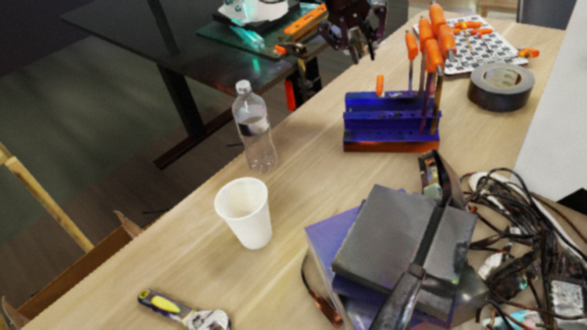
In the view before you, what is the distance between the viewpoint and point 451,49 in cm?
56.7

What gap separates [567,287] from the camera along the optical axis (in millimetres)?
495

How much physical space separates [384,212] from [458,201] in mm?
146

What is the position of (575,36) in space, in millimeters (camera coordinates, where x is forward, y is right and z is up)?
(468, 359, 164)

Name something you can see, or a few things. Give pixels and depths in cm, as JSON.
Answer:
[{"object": "small water bottle", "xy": [258, 157], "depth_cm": 74.2}, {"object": "grey duct tape roll", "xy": [490, 87], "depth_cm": 79.6}, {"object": "black box", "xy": [403, 236], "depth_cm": 48.7}]

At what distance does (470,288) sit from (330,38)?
1.623 feet

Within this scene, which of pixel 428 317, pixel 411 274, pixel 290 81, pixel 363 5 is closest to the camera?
pixel 411 274

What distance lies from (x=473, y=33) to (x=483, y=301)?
803 mm

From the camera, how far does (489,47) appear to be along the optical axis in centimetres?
97.1

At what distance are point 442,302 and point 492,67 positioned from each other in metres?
0.64

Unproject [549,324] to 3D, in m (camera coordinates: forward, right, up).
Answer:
(0.465, 0.324, -0.202)

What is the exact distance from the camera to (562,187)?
1.974ft

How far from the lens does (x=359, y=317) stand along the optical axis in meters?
0.46

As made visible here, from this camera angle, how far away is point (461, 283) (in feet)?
1.54

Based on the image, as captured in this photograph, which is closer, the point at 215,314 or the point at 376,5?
the point at 215,314

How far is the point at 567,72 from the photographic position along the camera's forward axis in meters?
0.50

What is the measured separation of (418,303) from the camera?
0.43 m

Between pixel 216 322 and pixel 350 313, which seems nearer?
pixel 350 313
